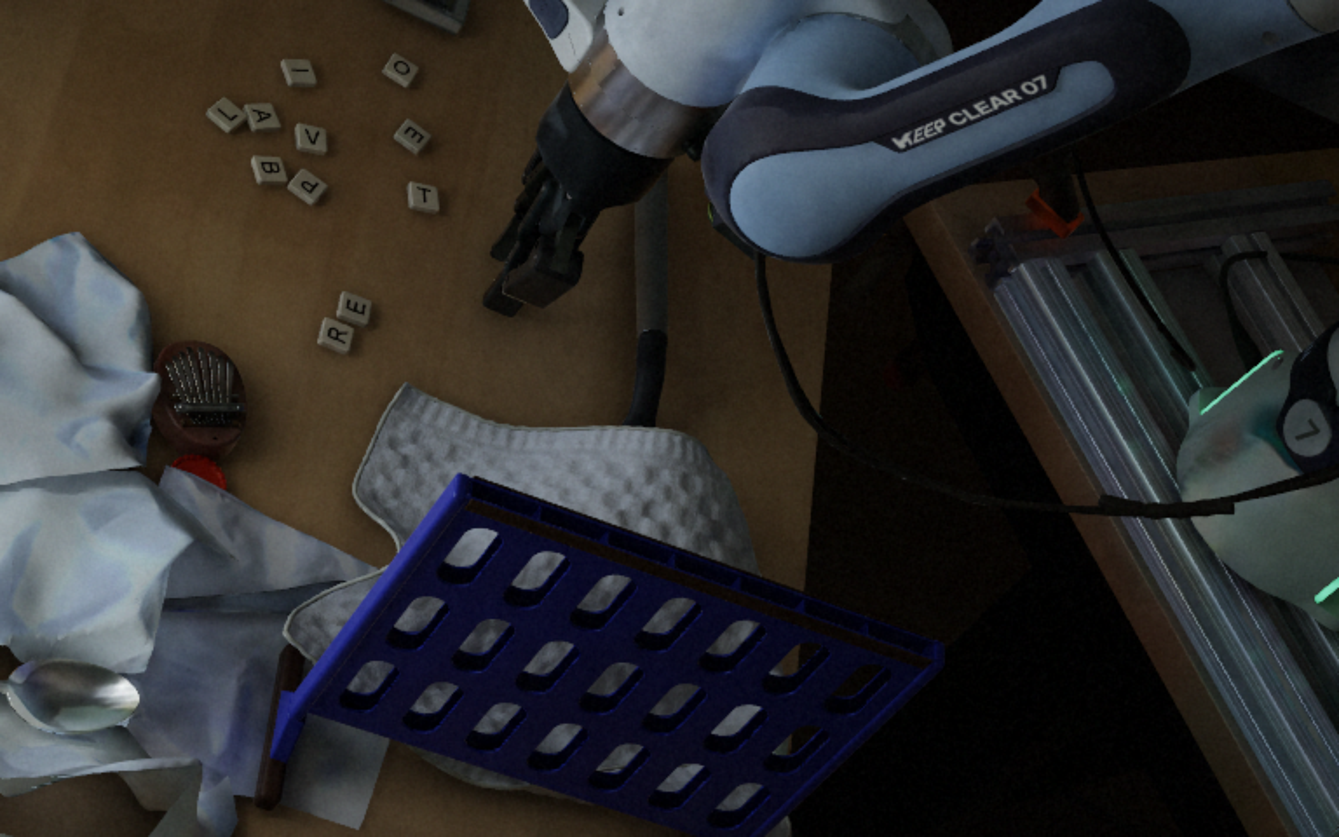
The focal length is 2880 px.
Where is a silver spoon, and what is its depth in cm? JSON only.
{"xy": [89, 707], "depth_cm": 143.2}
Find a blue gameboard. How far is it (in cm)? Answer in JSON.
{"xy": [659, 572], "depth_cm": 133.9}
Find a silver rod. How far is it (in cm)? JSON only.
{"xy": [652, 231], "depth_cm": 178.6}
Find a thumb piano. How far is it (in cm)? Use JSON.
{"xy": [190, 387], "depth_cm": 155.8}
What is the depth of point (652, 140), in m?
1.563
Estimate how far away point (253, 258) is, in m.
1.659
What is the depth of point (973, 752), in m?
2.046
